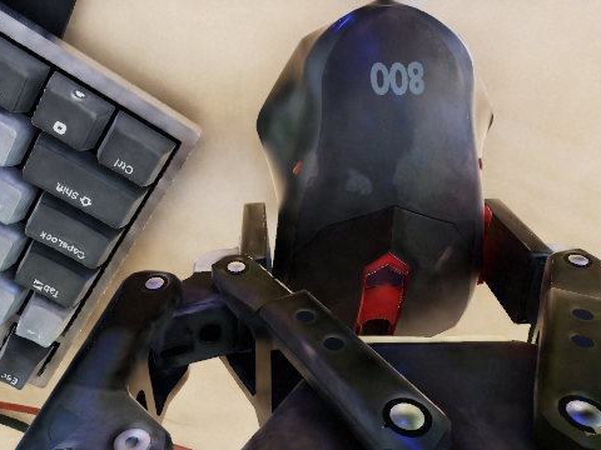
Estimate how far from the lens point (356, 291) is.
14.9 cm
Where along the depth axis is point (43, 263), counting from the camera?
18.1 cm
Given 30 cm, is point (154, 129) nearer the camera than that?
yes
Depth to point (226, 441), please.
27.5 cm
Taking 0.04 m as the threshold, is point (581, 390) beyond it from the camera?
yes
